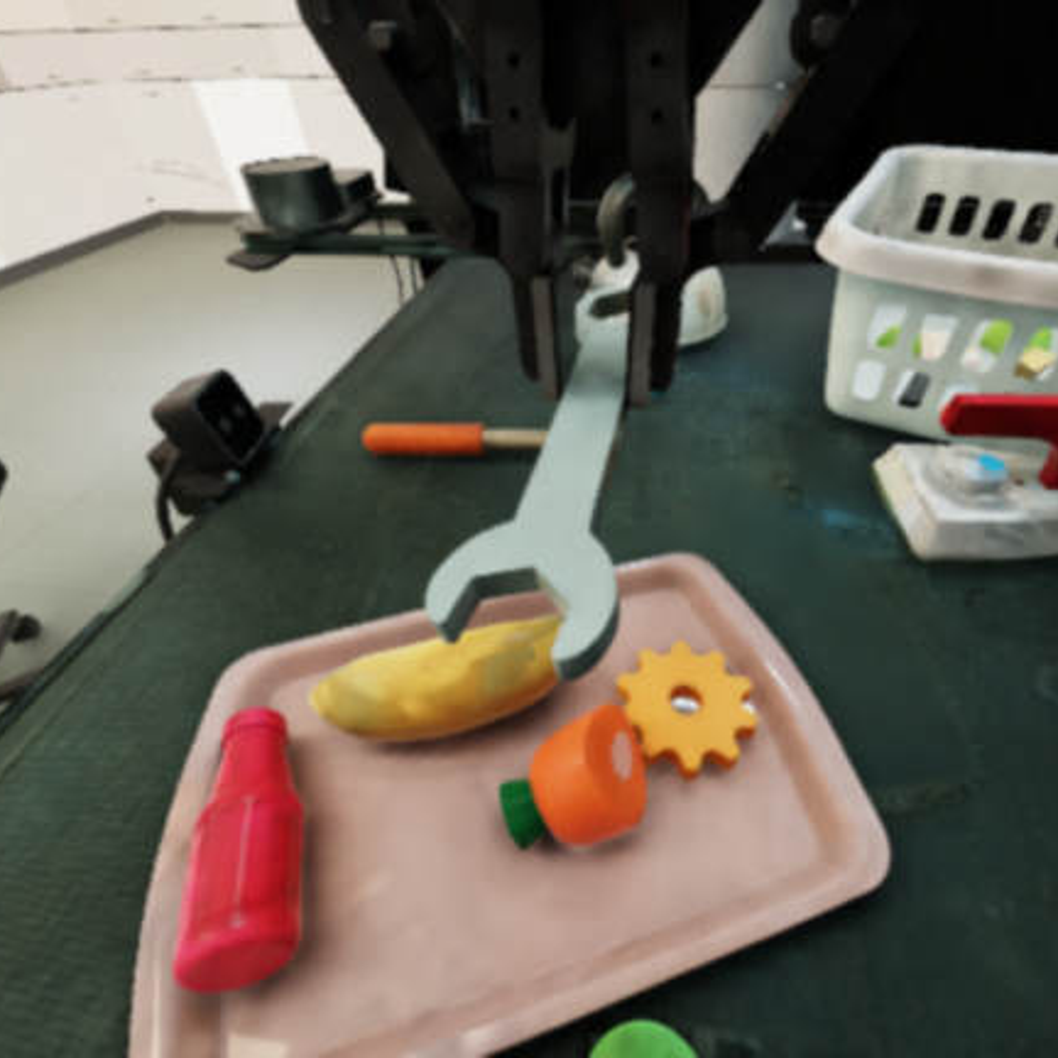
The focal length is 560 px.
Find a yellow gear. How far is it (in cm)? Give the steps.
Pixel: (709, 677)
Edge pixels: (671, 650), (708, 761)
Size in pixels = √((708 − 671)² + (761 − 650)²) = 117 px
Physical size ≈ 4.4 cm
Depth = focal length × physical size / size in pixels = 560 × 4.4 / 117 = 21.1 cm
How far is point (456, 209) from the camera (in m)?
0.143
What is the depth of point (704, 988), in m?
0.160
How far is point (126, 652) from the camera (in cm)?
25.0
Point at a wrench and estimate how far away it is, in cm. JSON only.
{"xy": [569, 473], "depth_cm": 14.9}
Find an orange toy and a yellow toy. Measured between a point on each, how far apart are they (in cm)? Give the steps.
Orange toy: pixel (598, 799), depth ≈ 16.4 cm
Yellow toy: pixel (351, 704), depth ≈ 19.3 cm
Offset across the image ≈ 8.7 cm
Depth offset = 19.3 − 16.4 = 2.9 cm
Straight-line distance = √(offset across the image² + depth offset²) = √(8.7² + 2.9²) = 9.2 cm
